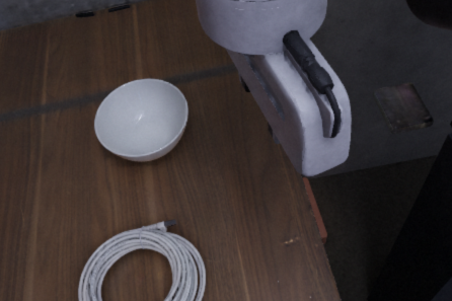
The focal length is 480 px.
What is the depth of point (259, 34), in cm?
29.4
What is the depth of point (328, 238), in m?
1.51
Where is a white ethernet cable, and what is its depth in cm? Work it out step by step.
Pixel: (92, 268)
Edge pixels: (82, 272), (205, 272)
Size in the image = 205 - 82 = 123 px
Actual size ≈ 16.1 cm
Depth = focal length · actual size / size in the image = 480 · 16.1 / 123 = 62.8 cm
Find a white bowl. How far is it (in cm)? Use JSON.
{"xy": [136, 116], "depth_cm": 77.5}
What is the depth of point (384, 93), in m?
0.79
